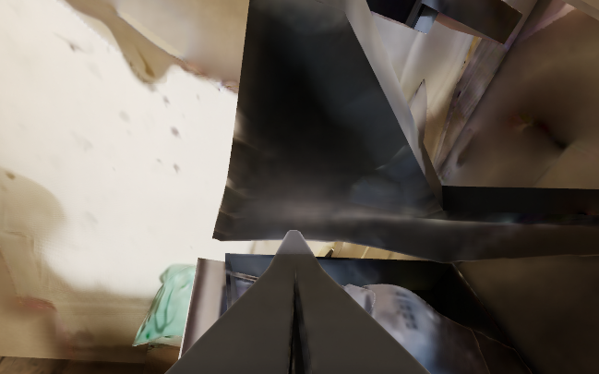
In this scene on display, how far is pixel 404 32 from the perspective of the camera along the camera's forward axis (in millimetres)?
428

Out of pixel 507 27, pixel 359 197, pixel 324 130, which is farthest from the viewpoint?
pixel 507 27

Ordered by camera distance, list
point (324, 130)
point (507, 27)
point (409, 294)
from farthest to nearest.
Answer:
point (409, 294), point (507, 27), point (324, 130)

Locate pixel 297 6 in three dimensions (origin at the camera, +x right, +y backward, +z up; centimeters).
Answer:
(0.0, -6.1, 3.7)

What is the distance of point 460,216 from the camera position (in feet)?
0.652

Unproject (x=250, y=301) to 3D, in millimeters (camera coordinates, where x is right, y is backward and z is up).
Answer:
(-11, -65, -25)

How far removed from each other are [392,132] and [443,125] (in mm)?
454

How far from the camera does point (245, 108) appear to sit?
0.095 m

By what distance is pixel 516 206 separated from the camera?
0.633 ft

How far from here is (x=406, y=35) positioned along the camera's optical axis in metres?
0.431

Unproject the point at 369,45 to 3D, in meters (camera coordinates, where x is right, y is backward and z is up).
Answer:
(0.018, -0.078, 0.036)

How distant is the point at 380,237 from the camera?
356 millimetres

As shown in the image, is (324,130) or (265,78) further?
(324,130)

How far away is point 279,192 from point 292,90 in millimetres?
96

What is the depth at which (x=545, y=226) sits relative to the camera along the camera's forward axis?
0.212m

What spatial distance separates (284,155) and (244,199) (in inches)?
3.08

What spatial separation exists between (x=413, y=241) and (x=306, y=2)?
33.6 centimetres

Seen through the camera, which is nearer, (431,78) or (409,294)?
(409,294)

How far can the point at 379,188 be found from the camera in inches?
5.78

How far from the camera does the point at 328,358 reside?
0.161 ft

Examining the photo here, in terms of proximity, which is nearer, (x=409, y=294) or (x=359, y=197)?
(x=359, y=197)

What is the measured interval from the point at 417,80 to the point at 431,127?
0.084m

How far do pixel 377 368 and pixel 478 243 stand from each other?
1.065 feet
